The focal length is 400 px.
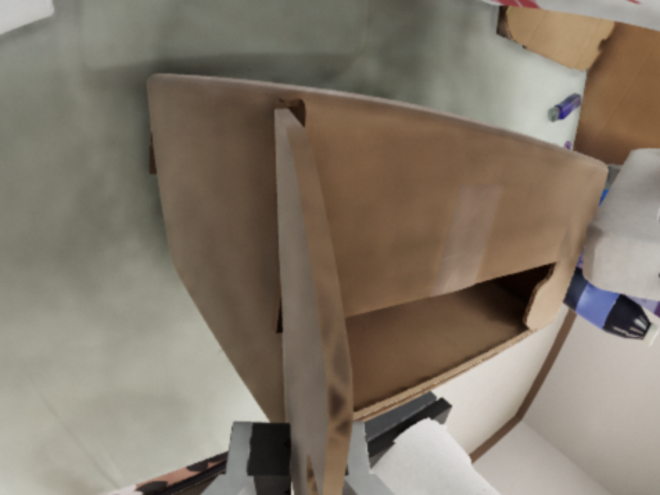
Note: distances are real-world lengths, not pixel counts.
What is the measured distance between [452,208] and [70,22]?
0.612ft

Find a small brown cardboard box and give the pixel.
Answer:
(326, 278)

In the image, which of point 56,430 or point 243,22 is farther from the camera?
point 56,430

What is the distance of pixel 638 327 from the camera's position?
0.464 m

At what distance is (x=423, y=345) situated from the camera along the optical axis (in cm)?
18.9

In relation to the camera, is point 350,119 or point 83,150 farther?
point 83,150

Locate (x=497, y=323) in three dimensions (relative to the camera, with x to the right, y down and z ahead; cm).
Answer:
(9.9, 4.4, 22.0)

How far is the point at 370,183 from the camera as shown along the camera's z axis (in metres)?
0.087

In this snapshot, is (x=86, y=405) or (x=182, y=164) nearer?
(x=182, y=164)

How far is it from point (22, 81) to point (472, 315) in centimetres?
27.1

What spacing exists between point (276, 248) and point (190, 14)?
0.531 feet

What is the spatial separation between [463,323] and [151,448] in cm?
26.6

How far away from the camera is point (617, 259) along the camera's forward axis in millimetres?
173

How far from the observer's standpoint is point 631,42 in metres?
0.381

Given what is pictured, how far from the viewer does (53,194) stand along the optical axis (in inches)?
6.76

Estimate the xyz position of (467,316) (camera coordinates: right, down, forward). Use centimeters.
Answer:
(8.1, 4.0, 22.2)

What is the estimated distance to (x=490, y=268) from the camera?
0.138 metres

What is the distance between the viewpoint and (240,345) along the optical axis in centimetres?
13.2
